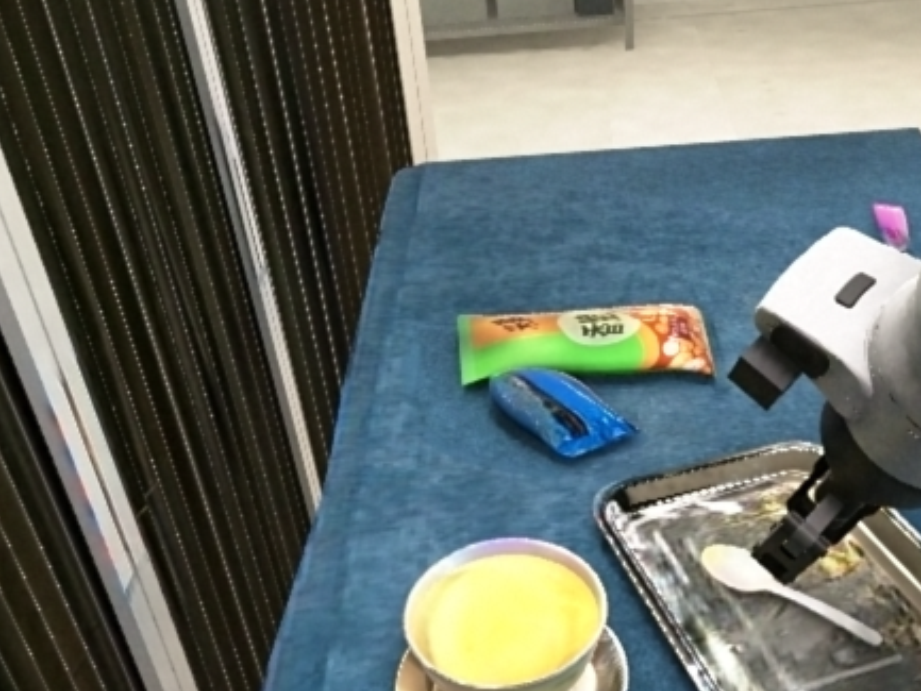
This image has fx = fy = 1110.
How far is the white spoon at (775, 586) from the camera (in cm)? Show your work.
True span ≈ 12.9 cm
Opposite edges: (704, 551), (882, 640)
Apparent span = √((882 − 704)² + (640 − 551)²) = 199 px
Depth = focal length × true span ÷ apparent span = 1110 × 12.9 ÷ 199 = 72.0 cm
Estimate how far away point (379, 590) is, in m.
0.772
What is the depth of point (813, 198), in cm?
121.0
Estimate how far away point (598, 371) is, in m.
0.946
